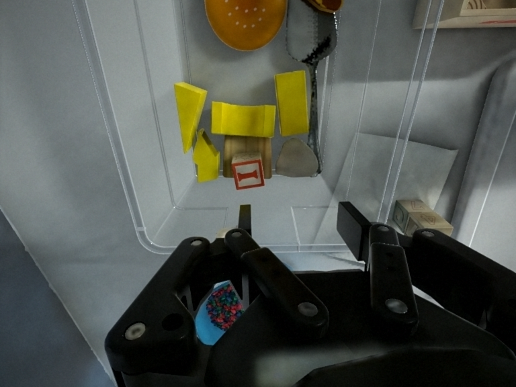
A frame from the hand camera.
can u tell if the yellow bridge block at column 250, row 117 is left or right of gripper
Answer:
Left for the yellow bridge block at column 250, row 117.
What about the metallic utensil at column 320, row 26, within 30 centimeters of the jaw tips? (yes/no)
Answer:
yes
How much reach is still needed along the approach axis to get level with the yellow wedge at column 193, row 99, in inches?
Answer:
I'd say 3.6 inches.
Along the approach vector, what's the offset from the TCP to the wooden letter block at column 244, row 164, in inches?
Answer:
3.6 inches forward.
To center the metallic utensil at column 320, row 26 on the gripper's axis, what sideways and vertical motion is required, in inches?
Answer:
Move the gripper 1.4 inches to the right and 5.4 inches up.
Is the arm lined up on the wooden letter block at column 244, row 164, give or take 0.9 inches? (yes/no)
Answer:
no
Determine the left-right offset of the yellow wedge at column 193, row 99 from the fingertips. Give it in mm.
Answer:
Looks like 80 millimeters to the left.
